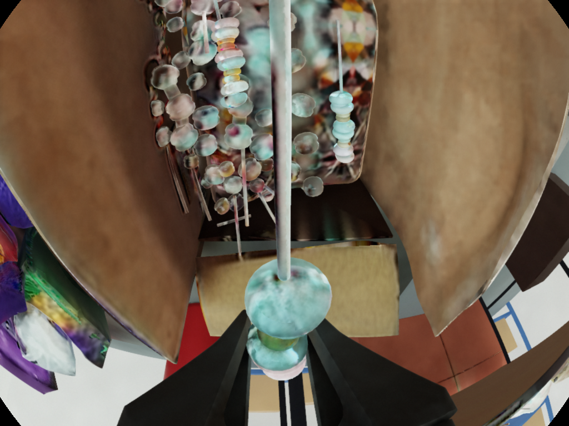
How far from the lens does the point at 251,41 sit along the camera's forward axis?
18.8 cm

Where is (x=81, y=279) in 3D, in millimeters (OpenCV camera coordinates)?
(-111, 36, 90)

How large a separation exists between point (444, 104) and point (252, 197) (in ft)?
0.908

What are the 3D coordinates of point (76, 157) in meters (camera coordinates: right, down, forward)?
(-0.120, -0.032, 0.095)

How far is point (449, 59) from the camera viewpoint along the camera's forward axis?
133 mm

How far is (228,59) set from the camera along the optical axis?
17.0 centimetres

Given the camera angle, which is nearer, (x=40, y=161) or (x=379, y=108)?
(x=40, y=161)

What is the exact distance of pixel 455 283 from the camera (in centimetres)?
16.6

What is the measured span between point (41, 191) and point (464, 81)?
282mm

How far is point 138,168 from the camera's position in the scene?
174 millimetres

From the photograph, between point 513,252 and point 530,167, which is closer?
point 530,167

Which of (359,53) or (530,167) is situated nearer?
(530,167)

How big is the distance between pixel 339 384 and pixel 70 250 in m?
0.134

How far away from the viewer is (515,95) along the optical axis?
7.9cm

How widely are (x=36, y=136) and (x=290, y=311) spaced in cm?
13.8

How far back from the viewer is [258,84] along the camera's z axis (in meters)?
0.216

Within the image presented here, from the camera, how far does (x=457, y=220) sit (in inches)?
6.63
